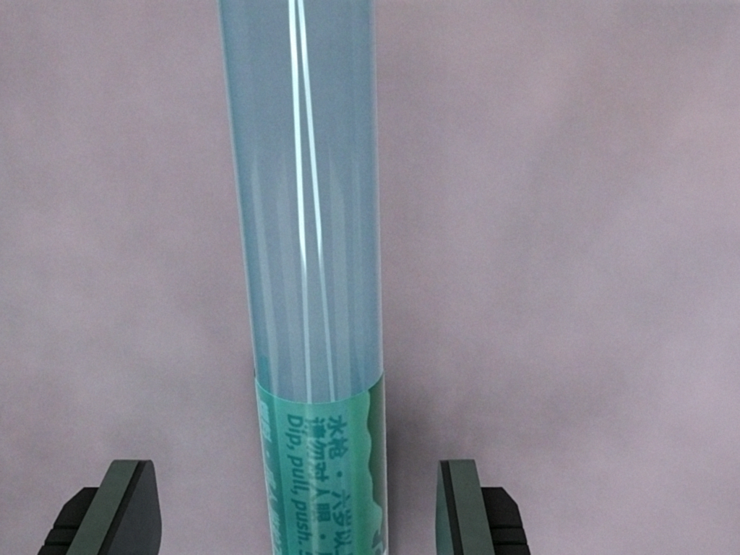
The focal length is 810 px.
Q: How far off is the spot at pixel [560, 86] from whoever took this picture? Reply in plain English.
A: About 155 millimeters from the camera.
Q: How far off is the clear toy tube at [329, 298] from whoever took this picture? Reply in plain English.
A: About 148 millimeters from the camera.
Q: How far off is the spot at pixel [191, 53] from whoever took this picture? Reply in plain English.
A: About 169 millimeters from the camera.
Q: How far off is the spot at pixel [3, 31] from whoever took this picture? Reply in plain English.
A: About 177 millimeters from the camera.
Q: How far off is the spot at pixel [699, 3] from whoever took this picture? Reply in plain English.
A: About 144 millimeters from the camera.
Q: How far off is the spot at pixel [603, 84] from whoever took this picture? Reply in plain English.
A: About 153 millimeters from the camera.
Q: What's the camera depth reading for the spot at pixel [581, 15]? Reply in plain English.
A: The spot at pixel [581, 15] sits about 149 millimeters away.
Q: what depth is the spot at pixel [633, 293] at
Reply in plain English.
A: That's 169 millimeters.
